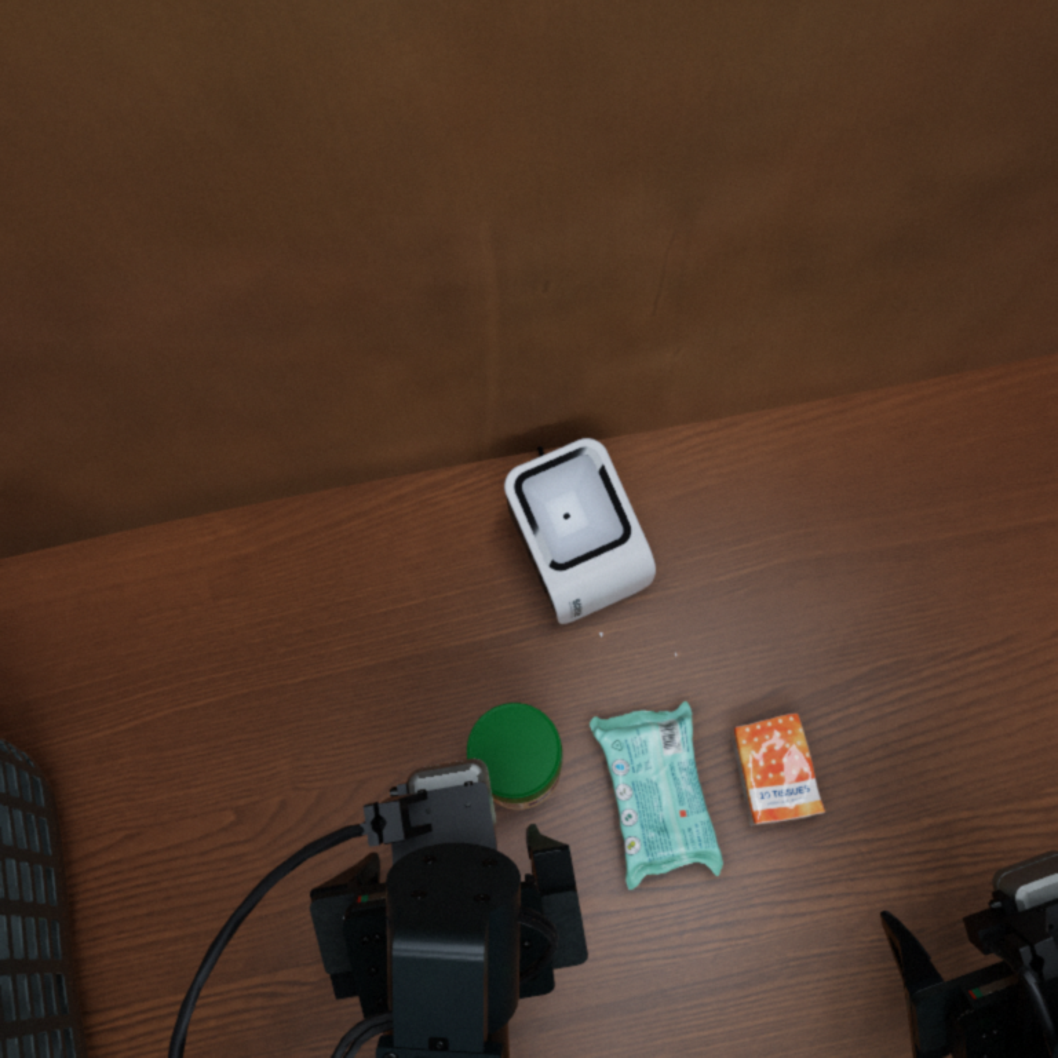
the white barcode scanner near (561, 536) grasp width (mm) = 88
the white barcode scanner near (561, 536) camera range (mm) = 784
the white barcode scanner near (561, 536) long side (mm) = 130
